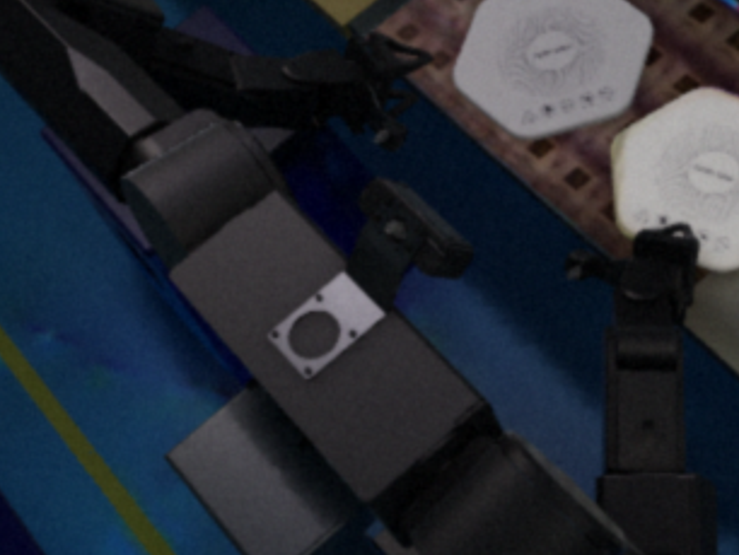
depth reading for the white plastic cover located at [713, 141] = 5.2 feet
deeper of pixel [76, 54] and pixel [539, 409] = pixel [539, 409]
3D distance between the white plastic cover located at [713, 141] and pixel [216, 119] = 2.2 feet
